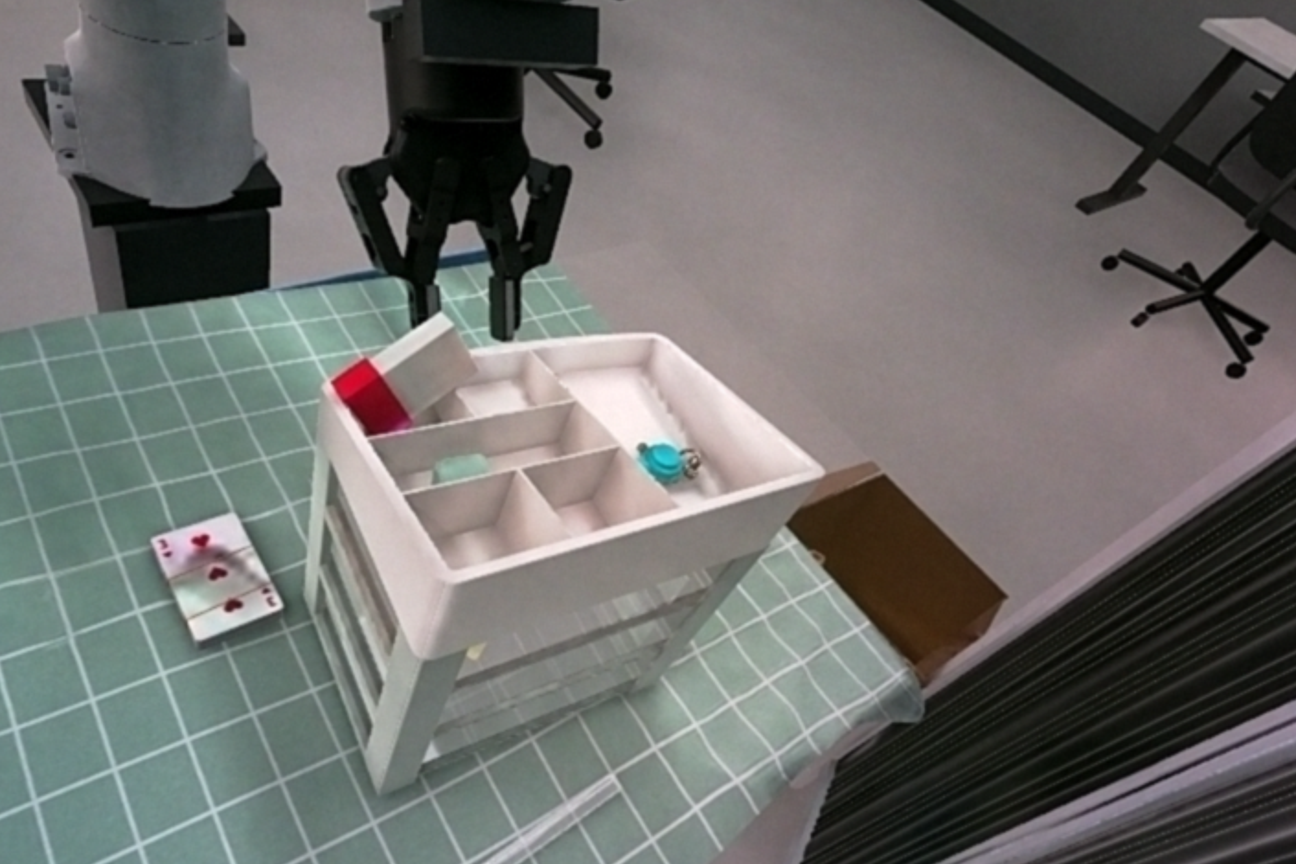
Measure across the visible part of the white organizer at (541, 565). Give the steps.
Actual size ≈ 31.4 cm
Edge pixels: (307, 605), (779, 430)
Size in the image = sqrt((779 - 307)^2 + (605 - 430)^2) = 503 px
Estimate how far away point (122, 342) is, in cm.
63.9
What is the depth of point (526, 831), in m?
0.500
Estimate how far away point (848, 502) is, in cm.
136.3
